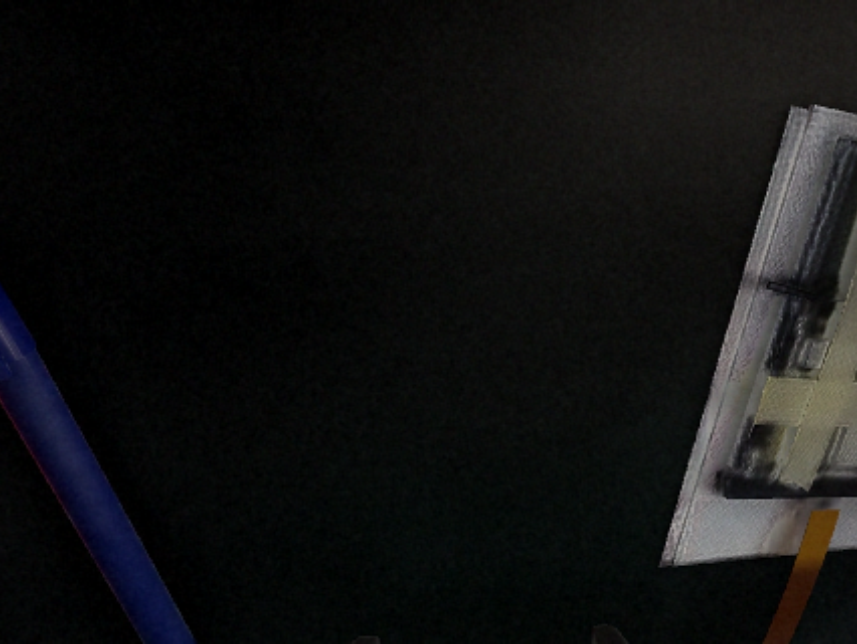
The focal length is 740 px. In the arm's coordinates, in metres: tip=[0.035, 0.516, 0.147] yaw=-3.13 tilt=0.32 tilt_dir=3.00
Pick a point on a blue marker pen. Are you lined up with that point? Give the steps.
Blue marker pen: at (41, 423)
Spot straight below the gripper: (372, 379)
Gap right in the picture ≈ -0.068 m
Gap up in the picture ≈ 0.010 m (measured parallel to the ground, though from here the point appears below the landing spot)
Picture right, in the arm's axes = (cos(yaw), sin(yaw)) = (cos(-3.13), sin(-3.13)) = (-1.000, -0.012)
Picture up, in the arm's axes = (-sin(yaw), cos(yaw)) = (0.012, -1.000)
Move = gap right * picture right + gap up * picture up = -0.068 * (-1.000, -0.012) + 0.010 * (0.012, -1.000) = (0.068, -0.009) m
Target = tip + move = (0.035, 0.516) + (0.068, -0.009) = (0.103, 0.507) m
Length of the move = sqrt(0.068^2 + (-0.009)^2) = 0.069 m
Lined up (within 0.02 m)? 0.069 >= 0.02, so no
